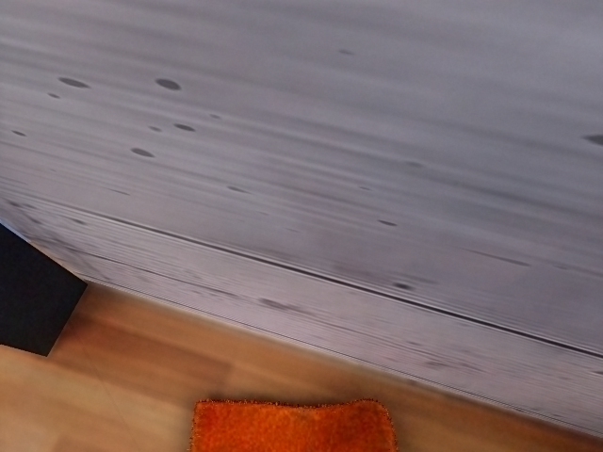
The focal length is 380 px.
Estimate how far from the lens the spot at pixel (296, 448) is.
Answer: Roughly 18.7 centimeters.
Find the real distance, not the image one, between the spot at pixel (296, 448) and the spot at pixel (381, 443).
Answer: It comes to 4.2 centimeters.
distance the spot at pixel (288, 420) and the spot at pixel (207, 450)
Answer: About 4.2 centimeters.
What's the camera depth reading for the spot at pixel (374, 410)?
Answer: Depth: 18.3 centimeters.
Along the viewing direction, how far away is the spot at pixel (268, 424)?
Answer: The depth is 19.3 centimeters.
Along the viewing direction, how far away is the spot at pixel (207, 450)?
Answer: Somewhere near 18.7 centimeters.
